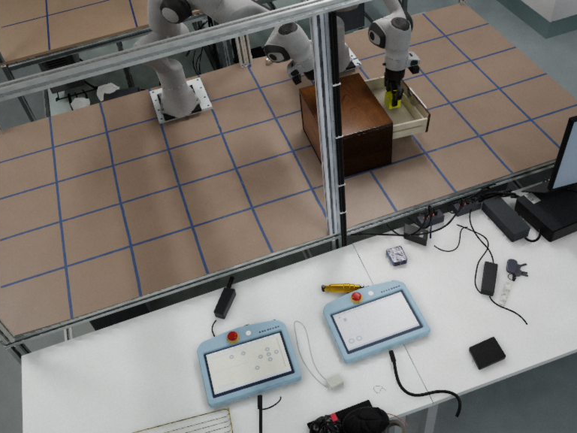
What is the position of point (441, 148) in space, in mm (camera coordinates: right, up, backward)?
(615, 273, -2385)

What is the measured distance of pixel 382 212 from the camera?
2189 millimetres

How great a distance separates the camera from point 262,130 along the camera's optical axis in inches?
101.33

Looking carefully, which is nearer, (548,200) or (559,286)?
(559,286)

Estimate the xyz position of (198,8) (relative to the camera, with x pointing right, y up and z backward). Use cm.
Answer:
(-32.1, 74.4, -212.8)

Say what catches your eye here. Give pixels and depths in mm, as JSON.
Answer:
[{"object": "teach pendant", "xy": [357, 328], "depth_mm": 1934}, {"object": "power brick", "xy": [225, 301], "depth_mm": 2050}, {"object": "black box", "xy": [490, 348], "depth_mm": 1848}, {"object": "dark grey block", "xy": [515, 223], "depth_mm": 2133}, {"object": "computer", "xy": [563, 207], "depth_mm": 2143}]

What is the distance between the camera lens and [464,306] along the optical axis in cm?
198.0

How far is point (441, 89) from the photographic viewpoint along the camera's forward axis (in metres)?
2.64

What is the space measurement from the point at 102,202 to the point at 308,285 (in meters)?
0.91

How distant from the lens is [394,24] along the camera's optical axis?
2.12 meters

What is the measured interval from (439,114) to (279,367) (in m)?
1.31

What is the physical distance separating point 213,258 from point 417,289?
72.2 centimetres

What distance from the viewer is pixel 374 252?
7.110 feet

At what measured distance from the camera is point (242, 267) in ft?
7.02

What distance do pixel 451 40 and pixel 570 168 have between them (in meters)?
1.12

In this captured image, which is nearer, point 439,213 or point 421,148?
point 439,213

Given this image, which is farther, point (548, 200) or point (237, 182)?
point (237, 182)

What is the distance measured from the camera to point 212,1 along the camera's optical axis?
2.08m
